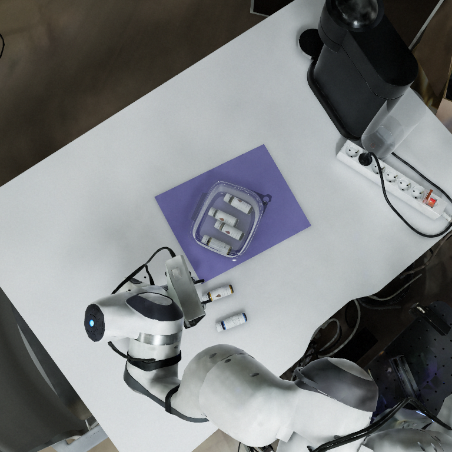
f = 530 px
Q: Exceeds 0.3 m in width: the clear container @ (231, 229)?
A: no
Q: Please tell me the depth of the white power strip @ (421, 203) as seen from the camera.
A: Roughly 1.42 m from the viewpoint.
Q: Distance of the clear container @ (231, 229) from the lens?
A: Its depth is about 1.32 m.
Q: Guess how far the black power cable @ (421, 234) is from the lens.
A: About 1.43 m from the camera.
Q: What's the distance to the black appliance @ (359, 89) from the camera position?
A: Roughly 1.31 m.
